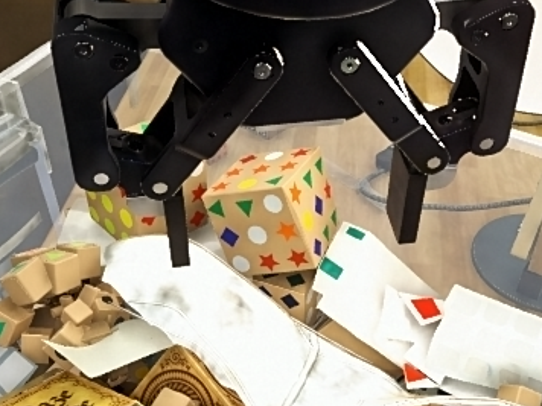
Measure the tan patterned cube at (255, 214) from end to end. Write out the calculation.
Actual size ≈ 8.0 cm
Edges: (211, 220), (334, 204)
Size in pixels = √((334 − 211)² + (220 − 204)²) = 124 px
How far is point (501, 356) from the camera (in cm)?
44.9
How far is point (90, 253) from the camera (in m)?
0.431
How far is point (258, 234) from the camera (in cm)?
44.5
